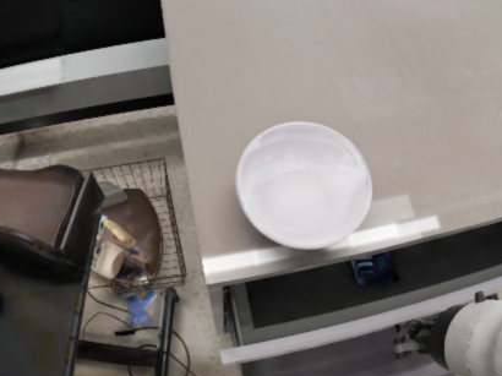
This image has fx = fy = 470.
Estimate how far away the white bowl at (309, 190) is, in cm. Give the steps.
Actual size ≈ 13.1 cm
Edges: (242, 154), (365, 216)
Size in the image = √((365 - 242)² + (216 - 154)²) = 138 px
Distance = focal length × actual size / size in the image = 470 × 13.1 / 138 = 44.6 cm
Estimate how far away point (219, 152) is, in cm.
52.1
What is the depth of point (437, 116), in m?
0.549
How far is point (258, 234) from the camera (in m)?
0.482
